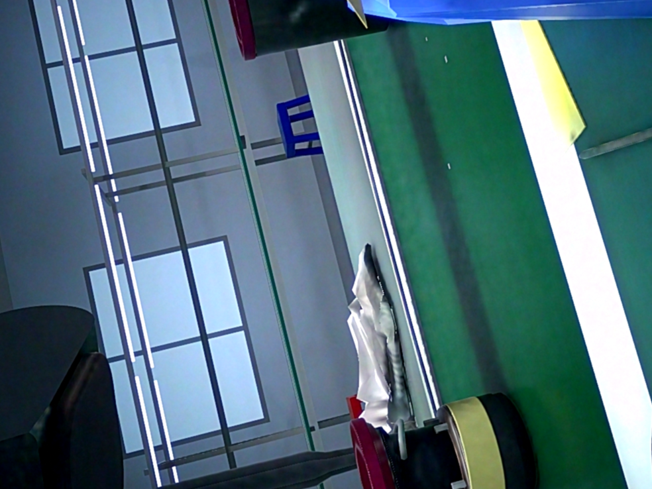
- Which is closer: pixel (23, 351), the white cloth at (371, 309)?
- Pixel (23, 351).
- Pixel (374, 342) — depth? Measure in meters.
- Approx. 0.88m.
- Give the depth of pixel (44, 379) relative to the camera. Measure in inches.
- Approx. 5in.
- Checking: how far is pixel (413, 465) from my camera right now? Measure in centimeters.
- Approx. 49cm.
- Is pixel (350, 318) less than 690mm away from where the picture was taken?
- No.
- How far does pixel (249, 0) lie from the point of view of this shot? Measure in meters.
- Approx. 0.57m.
